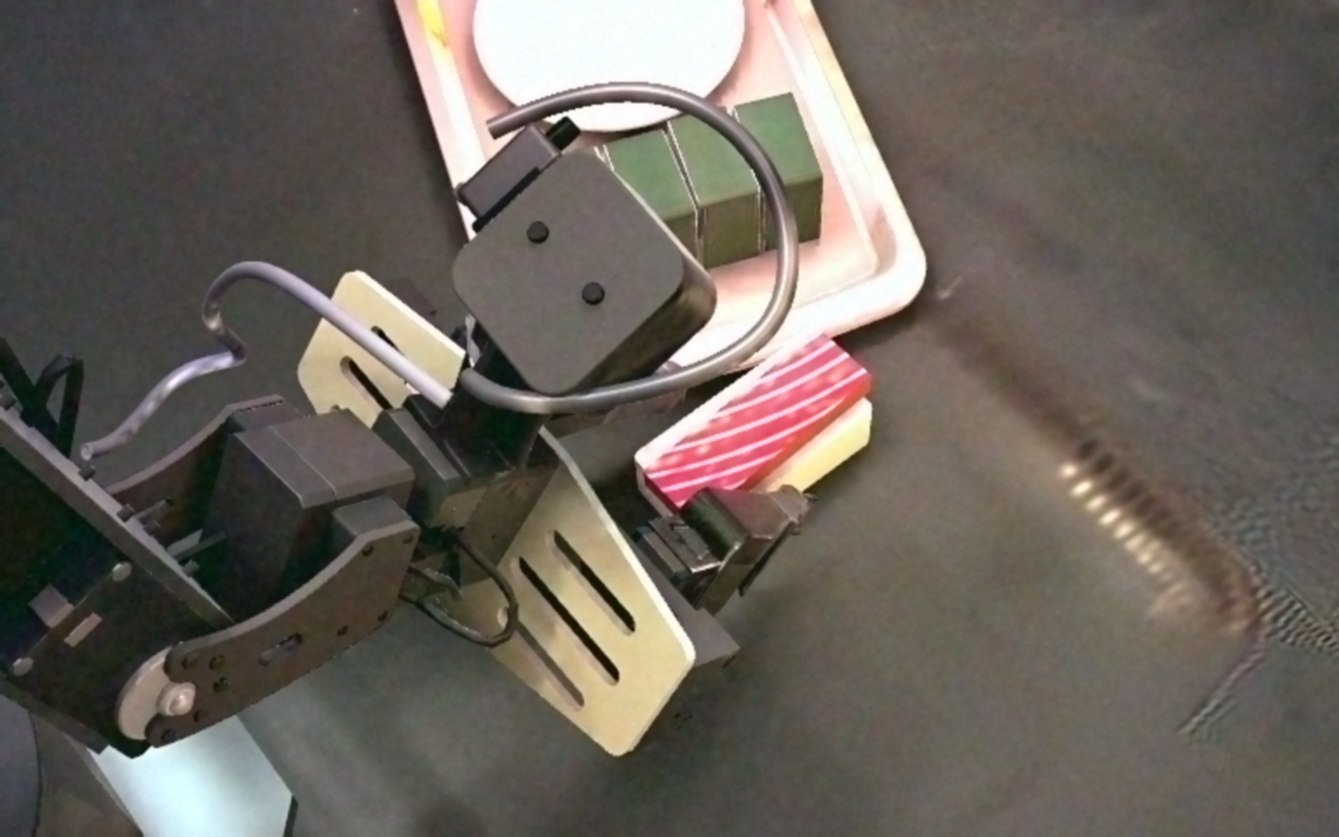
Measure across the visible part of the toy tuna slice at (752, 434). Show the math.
True span ≈ 7.7 cm
Edge pixels: (665, 505), (850, 356)
Apparent span = √((850 - 665)² + (505 - 356)²) = 238 px
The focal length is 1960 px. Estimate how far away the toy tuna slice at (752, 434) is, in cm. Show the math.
Depth = focal length × true span / apparent span = 1960 × 7.7 / 238 = 63.4 cm
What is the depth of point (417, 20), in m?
0.719
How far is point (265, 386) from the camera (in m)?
0.659
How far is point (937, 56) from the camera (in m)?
0.718
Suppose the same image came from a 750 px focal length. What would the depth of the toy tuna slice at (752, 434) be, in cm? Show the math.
Depth = focal length × true span / apparent span = 750 × 7.7 / 238 = 24.3 cm
